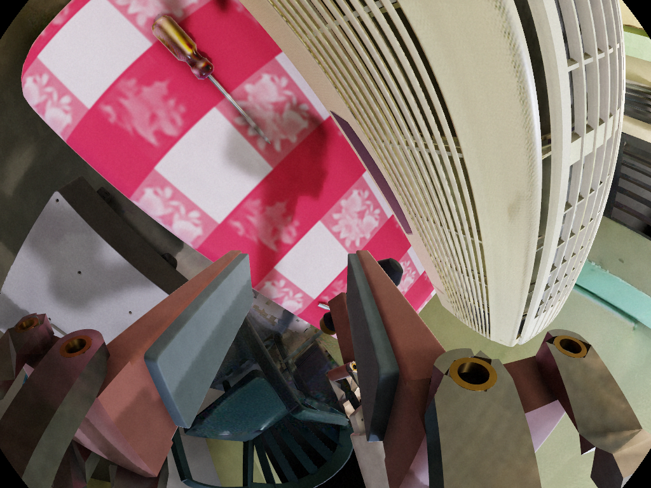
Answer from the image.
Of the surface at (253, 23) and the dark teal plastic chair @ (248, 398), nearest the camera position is the surface at (253, 23).
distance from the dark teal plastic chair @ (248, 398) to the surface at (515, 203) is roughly 1.052 metres
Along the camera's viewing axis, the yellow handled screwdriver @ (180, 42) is 0.166 metres out.
